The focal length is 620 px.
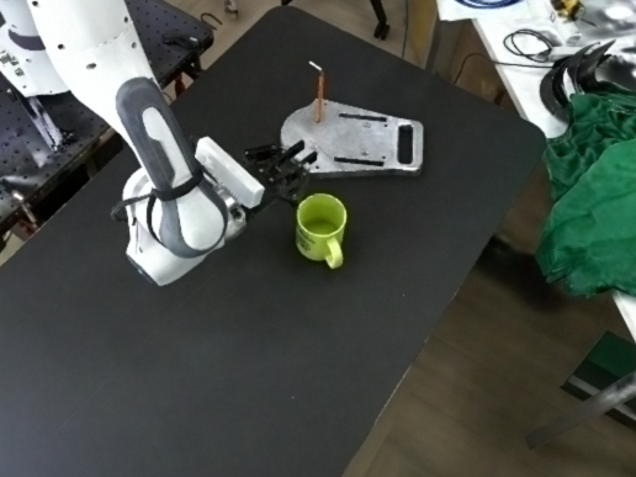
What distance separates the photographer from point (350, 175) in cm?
122.3

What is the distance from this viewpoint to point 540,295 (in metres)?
1.971

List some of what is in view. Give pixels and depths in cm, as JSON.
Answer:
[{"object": "yellow green mug", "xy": [323, 243], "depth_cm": 107.3}]

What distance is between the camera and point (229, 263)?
3.685 ft

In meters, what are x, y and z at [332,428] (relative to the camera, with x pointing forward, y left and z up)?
(0.998, -0.021, -0.298)

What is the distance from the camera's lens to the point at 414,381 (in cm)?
182.0

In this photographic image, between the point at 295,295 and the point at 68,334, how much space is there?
39.5 centimetres

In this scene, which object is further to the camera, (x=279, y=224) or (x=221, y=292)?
(x=279, y=224)

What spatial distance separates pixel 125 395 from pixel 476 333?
3.904 ft

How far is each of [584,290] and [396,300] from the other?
1.276 ft

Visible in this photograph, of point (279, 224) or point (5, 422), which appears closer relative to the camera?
point (5, 422)

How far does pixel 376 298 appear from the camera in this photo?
110.7cm

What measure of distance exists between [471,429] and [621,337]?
0.550 meters

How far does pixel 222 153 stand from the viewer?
36.82 inches

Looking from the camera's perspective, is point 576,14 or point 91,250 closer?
point 91,250

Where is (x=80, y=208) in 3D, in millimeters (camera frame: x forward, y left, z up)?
(1159, 454, 56)

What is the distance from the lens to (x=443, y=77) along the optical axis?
221.7 centimetres

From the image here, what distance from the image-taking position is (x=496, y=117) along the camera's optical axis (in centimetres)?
131.6
